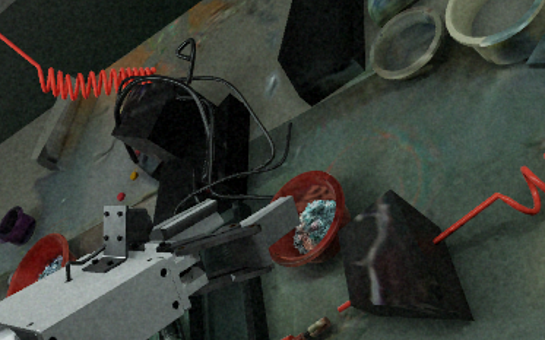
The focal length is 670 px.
the cream tub seen at x=510, y=16 distance from viewpoint = 1.02 m
lens-to-pixel x=330, y=76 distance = 1.27 m
pixel x=385, y=256 distance to camera = 0.92 m
true distance the cream tub seen at x=510, y=16 to pixel x=330, y=76 = 0.37 m
line length pixel x=532, y=118 to pixel x=385, y=256 = 0.31 m
depth order pixel x=275, y=317 vs pixel x=532, y=118 - farther = Pixel x=275, y=317
pixel x=437, y=149 or pixel x=279, y=164 in front = Pixel x=437, y=149
measured depth of pixel x=453, y=283 = 0.90 m
